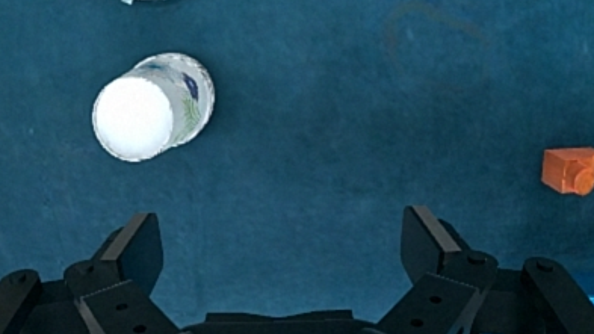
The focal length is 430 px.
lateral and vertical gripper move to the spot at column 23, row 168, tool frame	24cm left and 4cm down
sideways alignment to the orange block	25cm right
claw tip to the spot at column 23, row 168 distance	32cm
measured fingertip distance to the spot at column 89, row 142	27cm
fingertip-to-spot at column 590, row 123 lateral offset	31cm right
